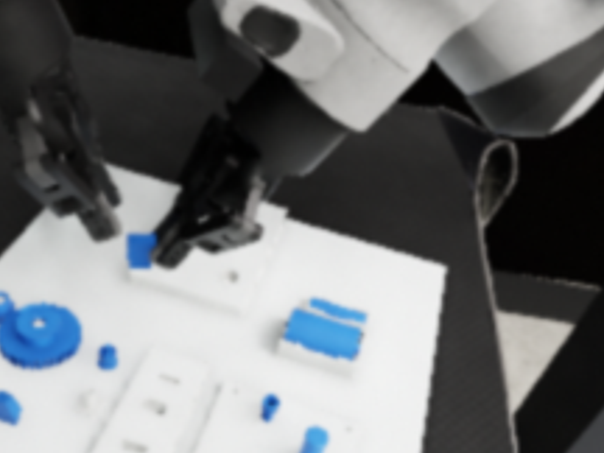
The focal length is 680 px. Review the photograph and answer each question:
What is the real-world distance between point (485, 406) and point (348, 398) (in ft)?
0.392

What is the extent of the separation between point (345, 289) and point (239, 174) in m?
0.225

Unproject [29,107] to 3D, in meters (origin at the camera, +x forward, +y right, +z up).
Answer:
(0.374, -0.151, 0.064)

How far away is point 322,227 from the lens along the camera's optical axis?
2.310ft

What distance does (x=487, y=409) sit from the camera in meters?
0.555

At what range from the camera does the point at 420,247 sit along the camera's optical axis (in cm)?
71.0

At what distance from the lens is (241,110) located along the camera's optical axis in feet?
1.389

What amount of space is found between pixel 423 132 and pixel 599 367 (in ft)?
1.170

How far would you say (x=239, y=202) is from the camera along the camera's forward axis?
437 mm

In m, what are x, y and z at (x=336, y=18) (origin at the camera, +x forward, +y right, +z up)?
(0.385, 0.018, 0.111)

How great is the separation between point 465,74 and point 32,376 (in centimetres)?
37.5

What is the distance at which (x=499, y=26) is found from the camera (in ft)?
1.436

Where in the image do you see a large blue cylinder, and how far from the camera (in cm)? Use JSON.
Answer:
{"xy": [345, 342], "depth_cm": 53.4}

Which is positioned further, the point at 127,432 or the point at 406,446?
the point at 406,446

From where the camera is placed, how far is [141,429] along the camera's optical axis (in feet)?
1.511

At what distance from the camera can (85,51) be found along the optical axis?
2.956 feet
